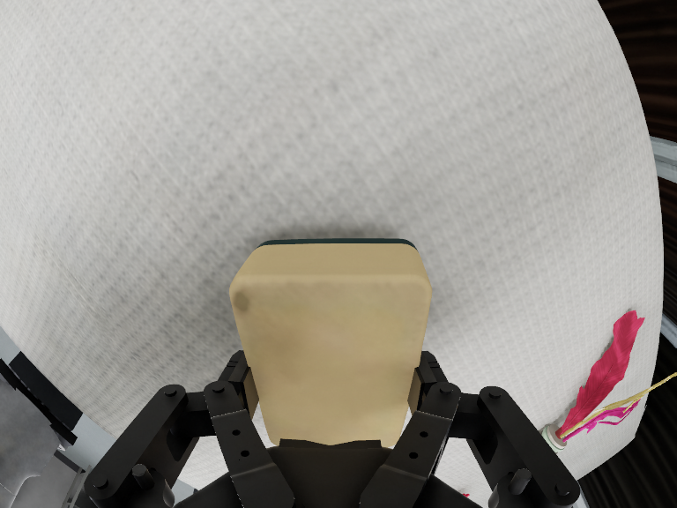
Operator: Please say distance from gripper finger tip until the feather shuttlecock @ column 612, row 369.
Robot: 11.1 in away.
